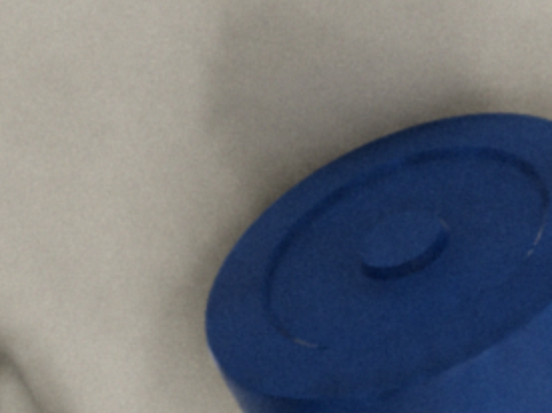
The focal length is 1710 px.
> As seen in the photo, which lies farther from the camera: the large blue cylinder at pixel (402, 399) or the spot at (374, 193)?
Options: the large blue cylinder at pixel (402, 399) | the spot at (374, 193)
the spot at (374, 193)
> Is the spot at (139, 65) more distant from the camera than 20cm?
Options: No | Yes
No
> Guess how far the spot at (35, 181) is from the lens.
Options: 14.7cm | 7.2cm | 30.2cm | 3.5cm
14.7cm
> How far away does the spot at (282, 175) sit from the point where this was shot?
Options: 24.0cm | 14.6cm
14.6cm
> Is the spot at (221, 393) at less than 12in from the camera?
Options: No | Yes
Yes
